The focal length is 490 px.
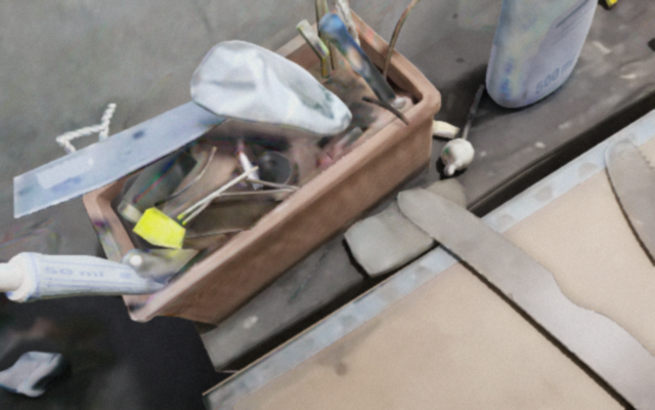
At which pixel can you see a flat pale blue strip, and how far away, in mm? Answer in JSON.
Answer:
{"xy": [71, 180], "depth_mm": 303}

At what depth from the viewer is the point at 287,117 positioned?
0.317 meters

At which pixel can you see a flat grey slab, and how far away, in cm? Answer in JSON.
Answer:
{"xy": [379, 236], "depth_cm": 42.5}

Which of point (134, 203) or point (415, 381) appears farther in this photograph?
point (415, 381)

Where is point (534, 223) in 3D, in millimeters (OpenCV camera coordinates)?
(170, 16, 402)

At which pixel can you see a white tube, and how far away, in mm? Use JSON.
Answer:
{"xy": [78, 274], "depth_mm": 289}

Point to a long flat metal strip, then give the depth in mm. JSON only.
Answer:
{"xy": [507, 272], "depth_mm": 386}

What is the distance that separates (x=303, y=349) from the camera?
0.409 m

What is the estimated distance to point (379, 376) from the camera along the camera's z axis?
38.8cm

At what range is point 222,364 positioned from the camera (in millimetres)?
433

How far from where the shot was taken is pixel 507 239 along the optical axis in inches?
15.55

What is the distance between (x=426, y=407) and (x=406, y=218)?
15.1cm

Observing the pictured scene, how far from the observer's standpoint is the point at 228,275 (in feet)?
1.229

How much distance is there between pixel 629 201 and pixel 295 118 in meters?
0.274

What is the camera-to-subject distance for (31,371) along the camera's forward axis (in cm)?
94.6

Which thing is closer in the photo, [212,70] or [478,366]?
[212,70]

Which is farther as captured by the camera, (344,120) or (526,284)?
(526,284)

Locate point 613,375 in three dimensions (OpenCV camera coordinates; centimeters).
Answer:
(20.0, 11.9, 34.3)

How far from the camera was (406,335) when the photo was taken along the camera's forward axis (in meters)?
0.394

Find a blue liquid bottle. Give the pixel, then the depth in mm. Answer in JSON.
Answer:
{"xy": [524, 72], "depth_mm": 399}

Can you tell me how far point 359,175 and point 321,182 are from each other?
0.042 metres

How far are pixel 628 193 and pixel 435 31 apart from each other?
232mm
